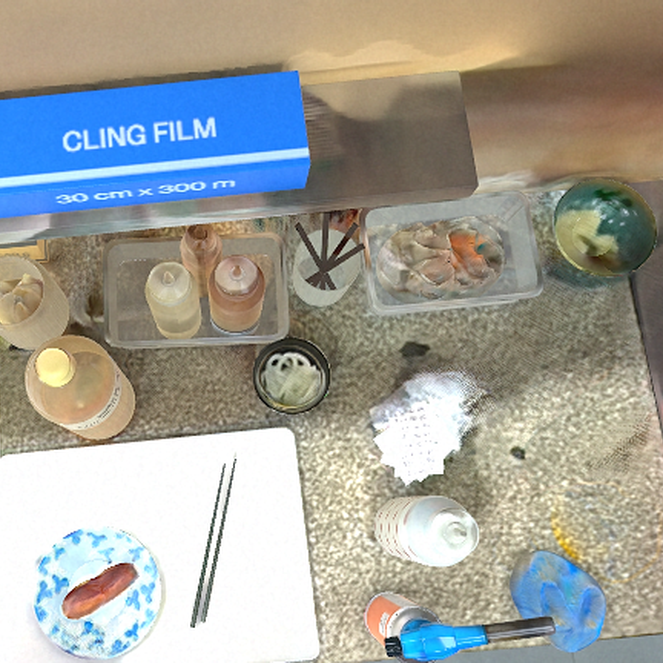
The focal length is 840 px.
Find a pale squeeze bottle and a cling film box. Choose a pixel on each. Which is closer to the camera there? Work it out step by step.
Pale squeeze bottle: pixel (164, 284), depth ≈ 97.4 cm
Cling film box: pixel (17, 141), depth ≈ 76.9 cm
Depths: 76.9 < 97.4
Answer: cling film box
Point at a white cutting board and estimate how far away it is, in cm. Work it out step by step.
Position in the image: (174, 479)
Opposite edges: (1, 572), (306, 542)
Apparent size = √((306 - 1)² + (572 - 542)²) = 306 px
Physical size ≈ 40.1 cm
Distance from the camera = focal length · physical size / apparent size = 840 · 40.1 / 306 = 110.1 cm
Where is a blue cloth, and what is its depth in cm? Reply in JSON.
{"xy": [540, 591], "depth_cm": 106.0}
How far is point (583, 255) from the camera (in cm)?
117.9
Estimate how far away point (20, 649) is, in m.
1.075
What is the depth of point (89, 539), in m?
1.092
